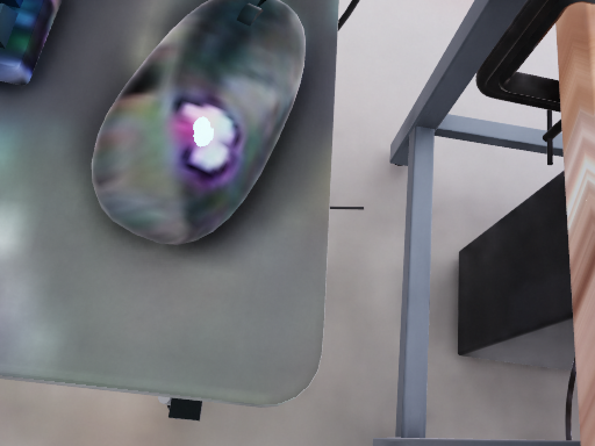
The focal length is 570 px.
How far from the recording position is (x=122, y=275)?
0.711 ft

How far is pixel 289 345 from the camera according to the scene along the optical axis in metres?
0.215

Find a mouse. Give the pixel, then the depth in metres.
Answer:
(214, 99), 0.206 metres

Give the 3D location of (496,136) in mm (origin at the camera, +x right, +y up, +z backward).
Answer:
(394, 171, -1126)

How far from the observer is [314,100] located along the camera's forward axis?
25.4cm

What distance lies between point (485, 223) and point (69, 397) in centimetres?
91.0

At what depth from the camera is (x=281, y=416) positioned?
3.480ft

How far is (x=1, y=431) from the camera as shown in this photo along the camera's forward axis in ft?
3.264

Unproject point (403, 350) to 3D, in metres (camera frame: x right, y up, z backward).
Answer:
(0.179, -0.214, -0.960)

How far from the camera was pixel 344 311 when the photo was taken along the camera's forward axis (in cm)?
114.5

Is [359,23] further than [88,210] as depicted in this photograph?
Yes

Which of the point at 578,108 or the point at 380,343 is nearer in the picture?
the point at 578,108

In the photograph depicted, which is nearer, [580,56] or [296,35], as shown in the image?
[296,35]

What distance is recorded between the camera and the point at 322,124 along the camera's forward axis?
251mm

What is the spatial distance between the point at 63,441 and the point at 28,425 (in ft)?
0.224

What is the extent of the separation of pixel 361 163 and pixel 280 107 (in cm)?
105.5

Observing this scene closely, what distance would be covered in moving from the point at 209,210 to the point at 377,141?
3.675 feet

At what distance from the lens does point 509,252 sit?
96.3 centimetres
